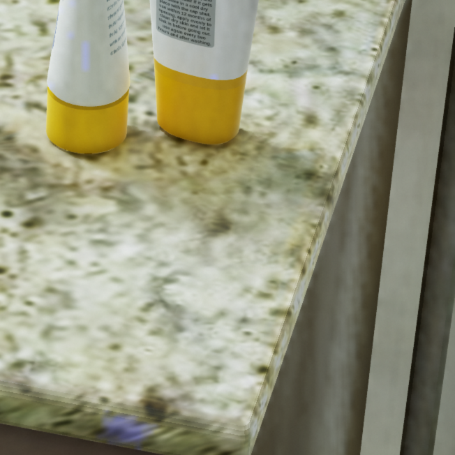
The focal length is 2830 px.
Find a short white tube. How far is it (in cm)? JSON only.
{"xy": [213, 52], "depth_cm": 111.9}
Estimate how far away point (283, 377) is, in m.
1.26
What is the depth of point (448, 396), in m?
1.68
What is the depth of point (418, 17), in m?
1.54
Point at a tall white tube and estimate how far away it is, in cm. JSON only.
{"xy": [79, 50], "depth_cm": 111.2}
